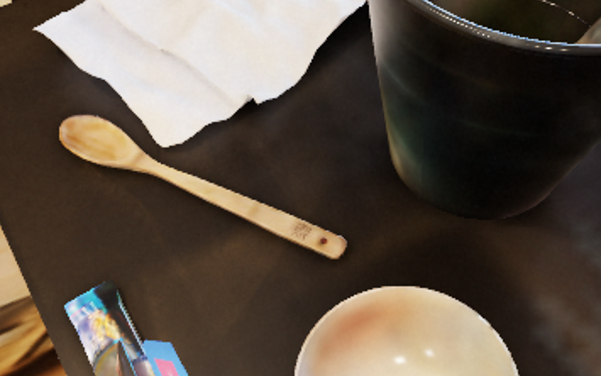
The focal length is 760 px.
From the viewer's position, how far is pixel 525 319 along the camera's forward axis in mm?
638

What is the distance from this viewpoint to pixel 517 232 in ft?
2.249

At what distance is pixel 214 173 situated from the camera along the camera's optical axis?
723mm

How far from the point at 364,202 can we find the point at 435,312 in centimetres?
14.9

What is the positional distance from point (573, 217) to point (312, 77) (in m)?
0.291

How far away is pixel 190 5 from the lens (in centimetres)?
80.9

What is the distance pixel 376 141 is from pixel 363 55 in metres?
0.112

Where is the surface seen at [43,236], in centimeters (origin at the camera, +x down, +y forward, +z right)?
(4.4, 68.5, -23.4)

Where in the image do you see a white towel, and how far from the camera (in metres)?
(171, 31), 0.795 metres

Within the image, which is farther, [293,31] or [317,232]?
[293,31]

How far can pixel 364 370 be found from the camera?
601 mm

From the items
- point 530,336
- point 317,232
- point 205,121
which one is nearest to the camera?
point 530,336

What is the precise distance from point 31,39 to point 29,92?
0.073 metres

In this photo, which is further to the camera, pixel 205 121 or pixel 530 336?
pixel 205 121

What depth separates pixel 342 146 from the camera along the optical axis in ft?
2.429

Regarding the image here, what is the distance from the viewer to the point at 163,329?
0.634m

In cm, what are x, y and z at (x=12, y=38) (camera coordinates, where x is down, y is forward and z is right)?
(-15.8, 82.2, -30.6)

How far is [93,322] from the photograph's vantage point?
2.024ft
